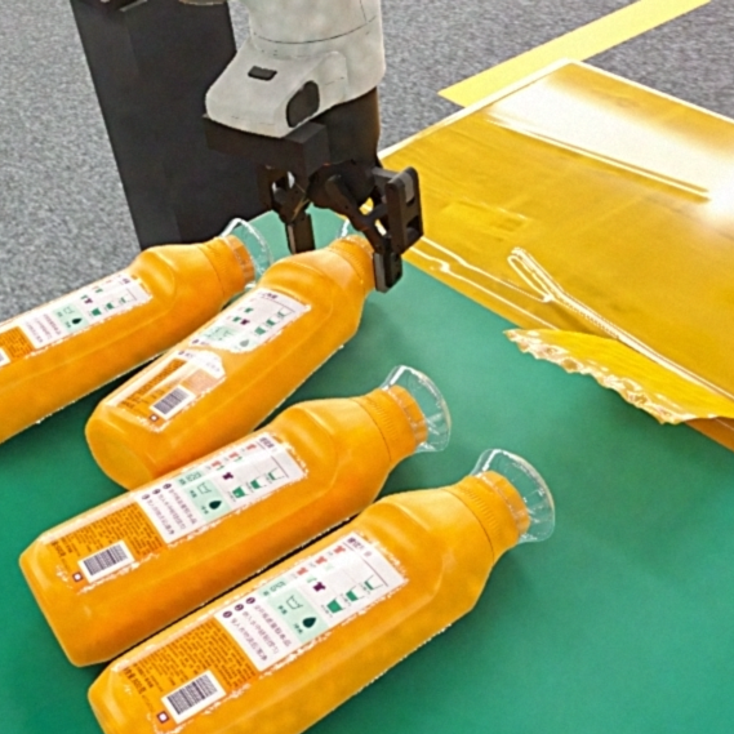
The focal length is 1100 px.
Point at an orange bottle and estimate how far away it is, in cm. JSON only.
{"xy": [147, 425], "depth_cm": 72.8}
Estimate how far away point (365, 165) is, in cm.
77.7
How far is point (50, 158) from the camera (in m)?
2.669
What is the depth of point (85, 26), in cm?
135.8
